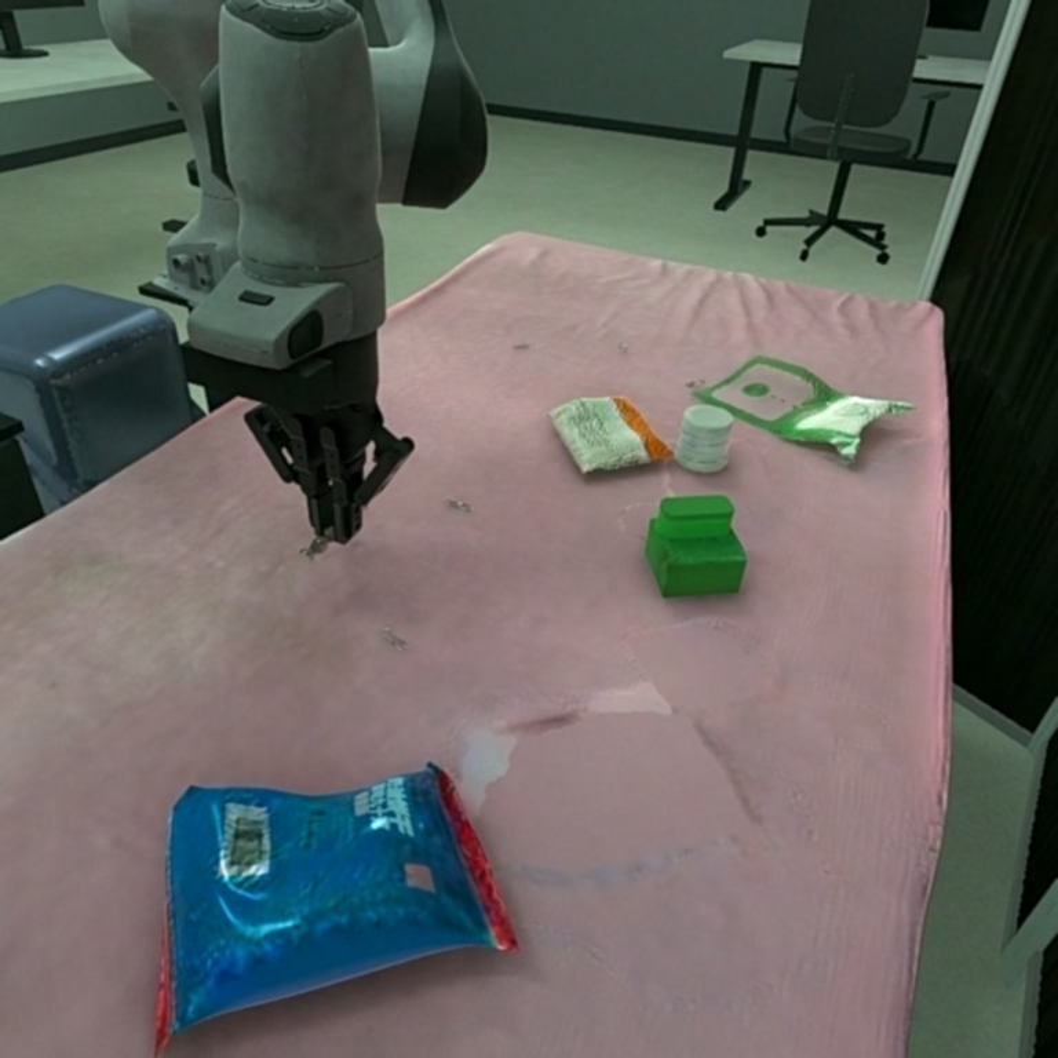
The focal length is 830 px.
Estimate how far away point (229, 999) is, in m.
0.378
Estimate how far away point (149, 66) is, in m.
0.943
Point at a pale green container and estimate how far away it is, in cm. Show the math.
Pixel: (690, 449)
Edge pixels: (678, 443), (728, 450)
Size in pixels = sqrt((728 - 678)**2 + (450 - 443)**2) = 50 px
Real size ~ 5.0 cm
Distance = focal length * real size / size in pixels = 830 * 5.0 / 50 = 83.0 cm
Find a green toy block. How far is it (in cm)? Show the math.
Pixel: (708, 547)
Edge pixels: (691, 496), (698, 595)
Size in pixels = sqrt((698 - 691)**2 + (595 - 496)**2) = 99 px
Real size ~ 8.1 cm
Distance = focal length * real size / size in pixels = 830 * 8.1 / 99 = 67.9 cm
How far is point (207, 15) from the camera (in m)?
0.922
